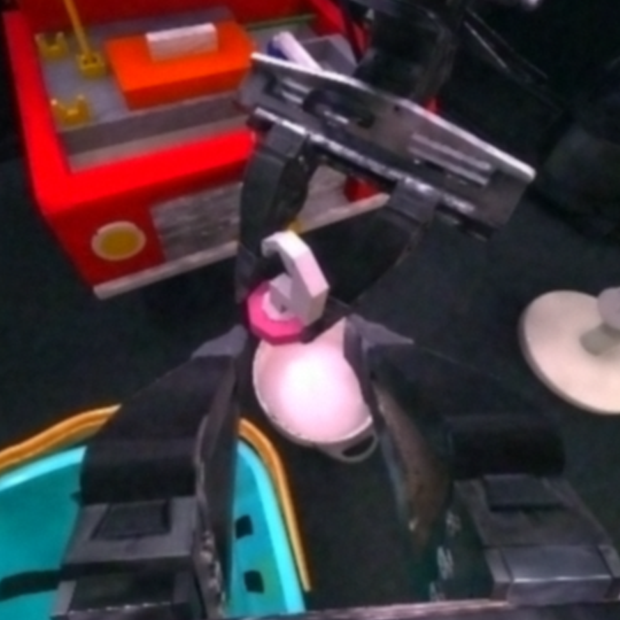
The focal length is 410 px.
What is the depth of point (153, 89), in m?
0.319
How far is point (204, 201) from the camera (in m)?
0.349
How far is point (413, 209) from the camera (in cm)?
18.5
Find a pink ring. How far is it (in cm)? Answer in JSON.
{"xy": [293, 332], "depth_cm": 20.7}
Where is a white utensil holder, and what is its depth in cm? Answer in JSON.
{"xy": [597, 349], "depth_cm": 41.1}
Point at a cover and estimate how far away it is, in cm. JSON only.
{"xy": [178, 77], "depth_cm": 32.5}
